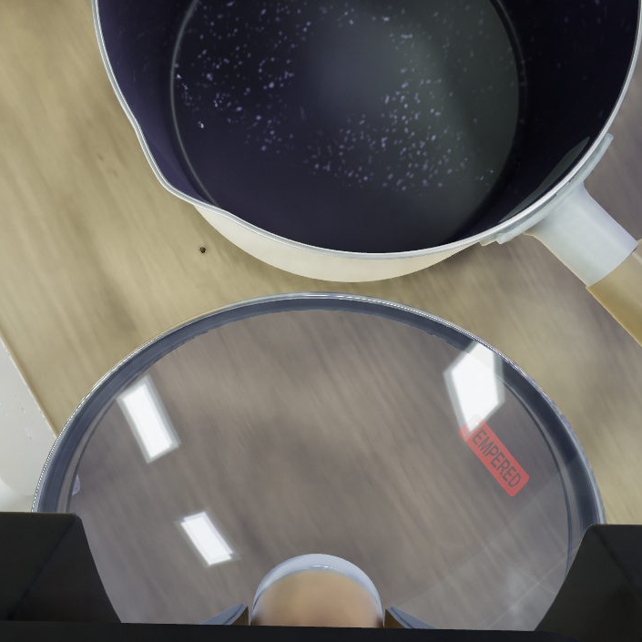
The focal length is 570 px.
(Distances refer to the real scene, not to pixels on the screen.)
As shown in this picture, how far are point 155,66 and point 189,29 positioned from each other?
28 millimetres

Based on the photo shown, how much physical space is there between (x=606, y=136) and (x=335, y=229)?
106 millimetres

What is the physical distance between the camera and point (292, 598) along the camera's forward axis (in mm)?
134

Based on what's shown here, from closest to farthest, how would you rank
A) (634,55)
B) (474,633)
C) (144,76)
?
(474,633) → (634,55) → (144,76)

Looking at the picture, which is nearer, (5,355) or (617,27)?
(617,27)

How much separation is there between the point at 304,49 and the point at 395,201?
0.075 metres

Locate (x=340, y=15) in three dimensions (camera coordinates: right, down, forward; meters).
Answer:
(0.008, -0.130, 0.242)

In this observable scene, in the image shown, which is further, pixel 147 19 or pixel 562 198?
pixel 147 19

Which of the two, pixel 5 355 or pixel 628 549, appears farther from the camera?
pixel 5 355

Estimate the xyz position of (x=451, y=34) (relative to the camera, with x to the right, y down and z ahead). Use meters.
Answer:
(0.056, -0.123, 0.244)

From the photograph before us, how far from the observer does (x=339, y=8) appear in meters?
0.242

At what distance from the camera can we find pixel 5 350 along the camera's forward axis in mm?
232

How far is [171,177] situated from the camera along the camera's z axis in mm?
169

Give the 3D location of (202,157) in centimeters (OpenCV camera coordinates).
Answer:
(-5.0, -6.9, 23.8)

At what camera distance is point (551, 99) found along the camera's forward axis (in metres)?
0.223

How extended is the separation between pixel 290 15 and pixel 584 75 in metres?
0.122

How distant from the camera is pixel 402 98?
0.795 ft

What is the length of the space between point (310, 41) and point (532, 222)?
133 millimetres

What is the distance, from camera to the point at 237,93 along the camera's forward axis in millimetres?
239

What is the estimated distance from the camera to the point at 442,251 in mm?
165

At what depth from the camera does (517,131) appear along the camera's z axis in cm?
24.4

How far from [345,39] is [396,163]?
57 mm

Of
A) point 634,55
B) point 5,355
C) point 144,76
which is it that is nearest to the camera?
point 634,55
